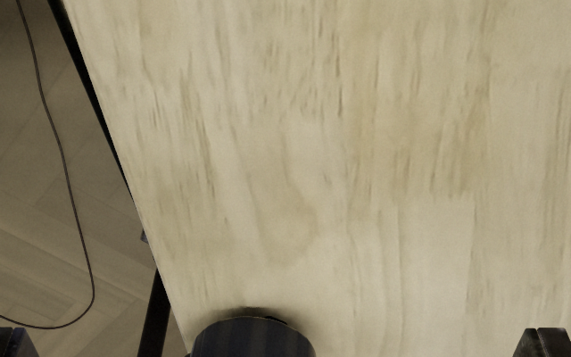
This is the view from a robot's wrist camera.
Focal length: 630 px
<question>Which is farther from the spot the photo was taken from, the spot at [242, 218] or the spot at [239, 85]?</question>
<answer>The spot at [242, 218].</answer>
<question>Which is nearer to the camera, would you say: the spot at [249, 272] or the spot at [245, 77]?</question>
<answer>The spot at [245, 77].</answer>
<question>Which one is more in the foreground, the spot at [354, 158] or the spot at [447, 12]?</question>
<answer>The spot at [447, 12].</answer>
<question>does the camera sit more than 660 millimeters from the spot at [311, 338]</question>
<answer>No.</answer>
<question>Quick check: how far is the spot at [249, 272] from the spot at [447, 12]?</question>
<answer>Approximately 143 millimeters.</answer>
